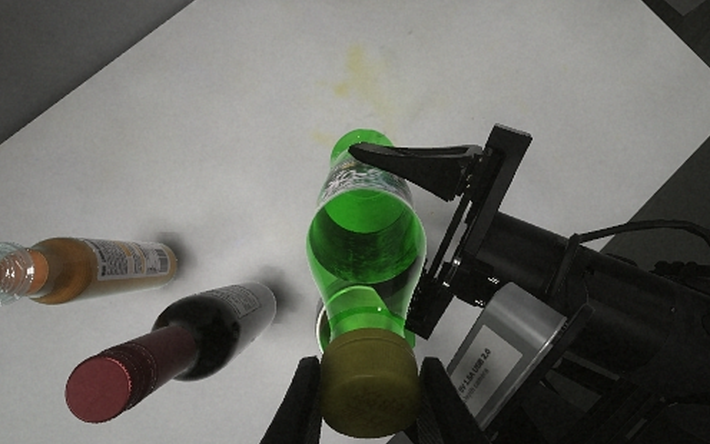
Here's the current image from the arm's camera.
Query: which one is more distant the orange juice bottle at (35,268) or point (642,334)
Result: orange juice bottle at (35,268)
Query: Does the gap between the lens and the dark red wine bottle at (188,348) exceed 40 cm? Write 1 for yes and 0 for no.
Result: 0
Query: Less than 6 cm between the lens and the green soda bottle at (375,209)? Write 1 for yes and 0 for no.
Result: 0
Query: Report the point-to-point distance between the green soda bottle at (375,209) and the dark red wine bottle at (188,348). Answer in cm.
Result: 14.5
